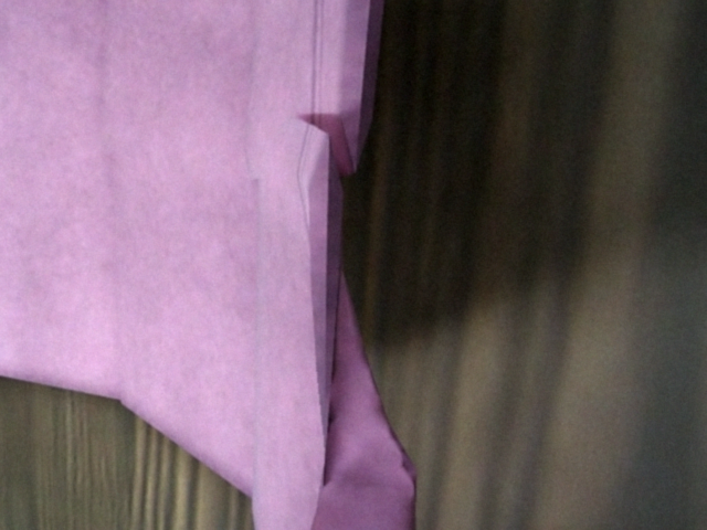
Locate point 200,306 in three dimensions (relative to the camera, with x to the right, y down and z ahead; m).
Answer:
(-0.034, 0.009, 0.186)

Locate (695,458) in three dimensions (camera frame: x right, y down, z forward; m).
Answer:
(0.071, 0.040, 0.173)

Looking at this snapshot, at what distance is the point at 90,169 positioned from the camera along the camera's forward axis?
0.23 m

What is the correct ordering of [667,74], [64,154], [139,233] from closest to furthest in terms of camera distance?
[667,74], [139,233], [64,154]

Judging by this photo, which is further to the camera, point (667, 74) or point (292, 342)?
point (667, 74)

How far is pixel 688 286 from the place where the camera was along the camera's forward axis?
169 mm

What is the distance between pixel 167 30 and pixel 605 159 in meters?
0.10

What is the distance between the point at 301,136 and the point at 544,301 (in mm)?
94

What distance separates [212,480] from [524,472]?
0.09 metres

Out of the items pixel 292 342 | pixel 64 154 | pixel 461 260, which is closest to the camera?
pixel 292 342

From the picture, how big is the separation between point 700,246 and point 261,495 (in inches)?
3.86

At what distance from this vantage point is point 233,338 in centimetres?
17.5

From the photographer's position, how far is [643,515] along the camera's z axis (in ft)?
0.59

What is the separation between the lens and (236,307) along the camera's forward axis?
172mm

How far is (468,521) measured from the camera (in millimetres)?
198

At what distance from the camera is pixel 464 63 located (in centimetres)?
18.4

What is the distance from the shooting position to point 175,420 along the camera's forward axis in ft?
0.67

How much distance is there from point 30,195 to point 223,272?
94 mm

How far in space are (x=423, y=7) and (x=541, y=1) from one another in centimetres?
2.6

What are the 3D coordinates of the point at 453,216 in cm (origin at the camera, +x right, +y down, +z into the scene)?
(2.3, -1.1, 19.0)

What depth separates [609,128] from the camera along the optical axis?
0.17 metres

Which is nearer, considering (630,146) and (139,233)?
(630,146)

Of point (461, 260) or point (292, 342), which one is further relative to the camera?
point (461, 260)
